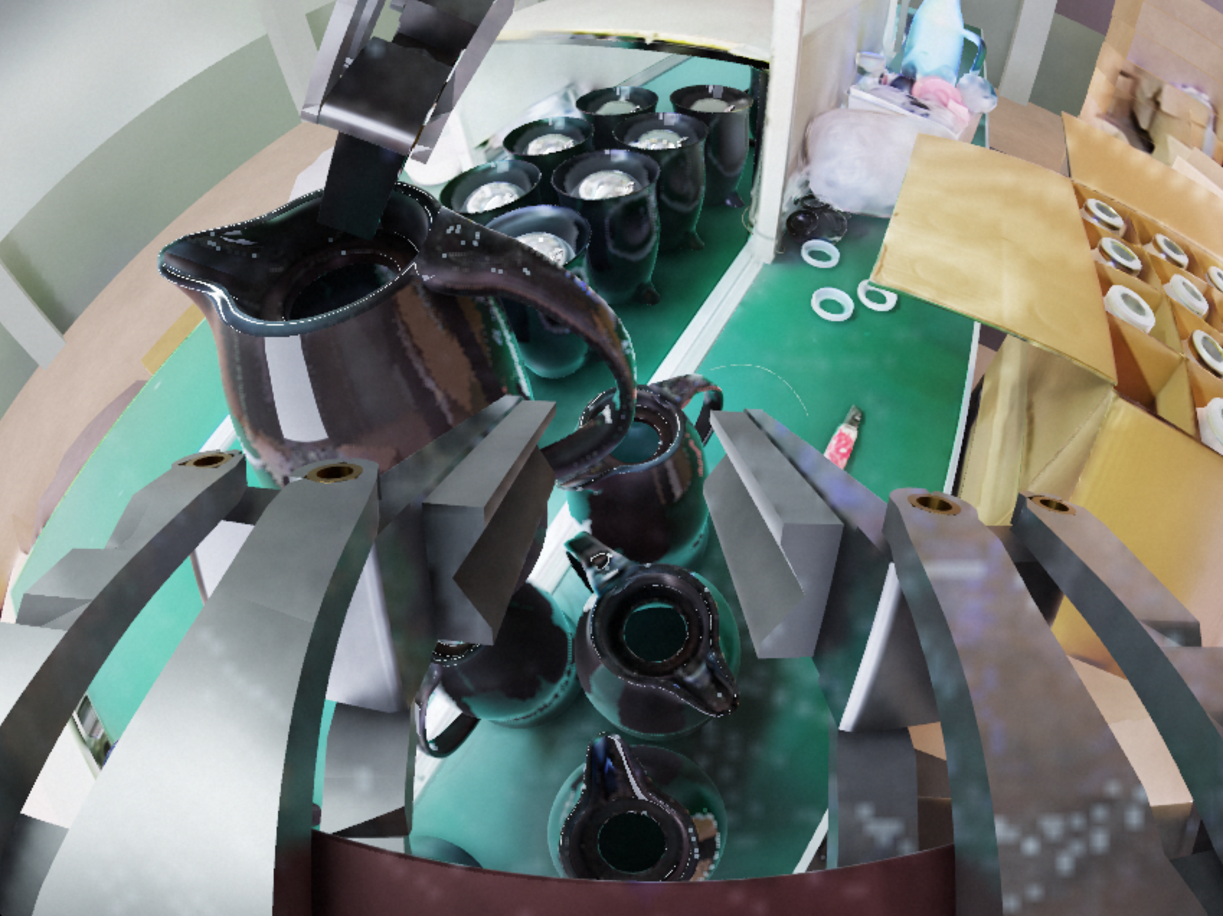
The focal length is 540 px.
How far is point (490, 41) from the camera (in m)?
0.076
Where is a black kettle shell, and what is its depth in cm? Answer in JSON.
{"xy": [666, 696], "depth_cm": 29.3}
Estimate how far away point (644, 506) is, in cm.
38.4
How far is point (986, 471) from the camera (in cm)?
61.4
